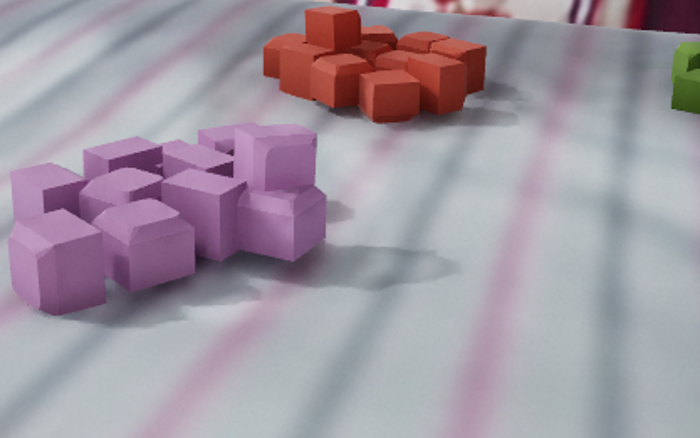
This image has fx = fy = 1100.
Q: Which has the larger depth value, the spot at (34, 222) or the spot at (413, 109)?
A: spot at (413, 109)
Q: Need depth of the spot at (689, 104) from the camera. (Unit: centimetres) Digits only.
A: 22.6
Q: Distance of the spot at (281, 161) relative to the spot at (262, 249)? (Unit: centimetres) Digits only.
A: 1.2
